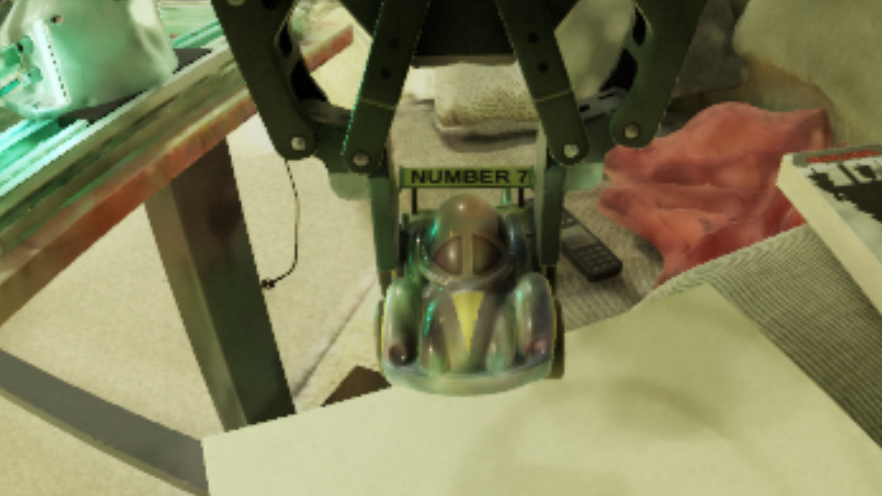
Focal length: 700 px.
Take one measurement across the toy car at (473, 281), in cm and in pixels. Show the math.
Actual size ~ 6.3 cm
Opposite edges: (378, 281), (556, 281)
Apparent size = 556 - 378 = 178 px
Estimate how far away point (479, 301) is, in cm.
21.2
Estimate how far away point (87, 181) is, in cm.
50.2
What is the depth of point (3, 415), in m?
1.18
